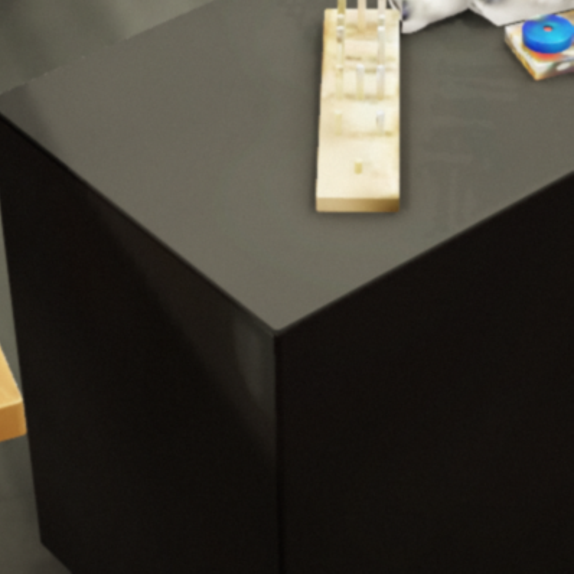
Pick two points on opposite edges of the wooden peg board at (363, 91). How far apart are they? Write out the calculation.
Actual size ≈ 5.3 cm
Edge pixels: (321, 91), (399, 91)
Apparent size = 399 − 321 = 78 px
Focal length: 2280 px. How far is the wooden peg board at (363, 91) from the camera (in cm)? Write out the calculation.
Depth = focal length × actual size / apparent size = 2280 × 5.3 / 78 = 154.9 cm
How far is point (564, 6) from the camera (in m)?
1.65
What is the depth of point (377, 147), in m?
1.51
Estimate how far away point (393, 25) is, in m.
1.62
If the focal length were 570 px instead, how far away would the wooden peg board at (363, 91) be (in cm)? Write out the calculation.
Depth = focal length × actual size / apparent size = 570 × 5.3 / 78 = 38.7 cm
